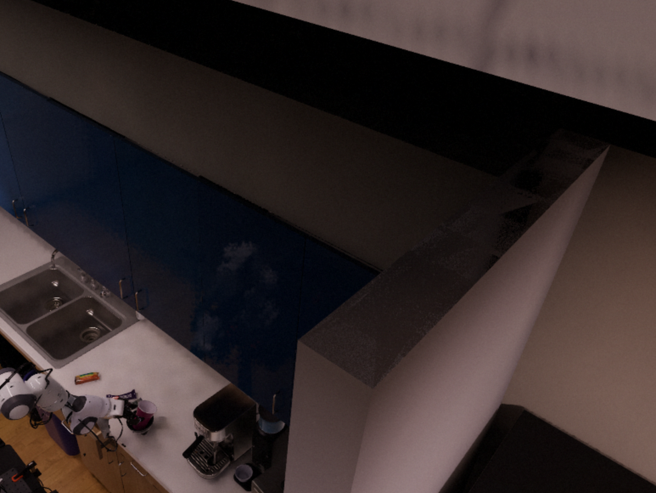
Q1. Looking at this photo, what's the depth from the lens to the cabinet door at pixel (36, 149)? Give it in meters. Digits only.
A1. 2.42

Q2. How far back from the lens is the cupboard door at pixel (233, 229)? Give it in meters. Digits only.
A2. 1.77

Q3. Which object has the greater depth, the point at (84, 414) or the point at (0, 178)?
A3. point at (0, 178)

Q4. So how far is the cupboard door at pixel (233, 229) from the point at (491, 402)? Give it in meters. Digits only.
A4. 0.93

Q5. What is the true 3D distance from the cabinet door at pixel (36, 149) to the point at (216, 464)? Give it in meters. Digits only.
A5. 1.59

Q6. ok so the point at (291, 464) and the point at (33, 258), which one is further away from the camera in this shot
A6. point at (33, 258)

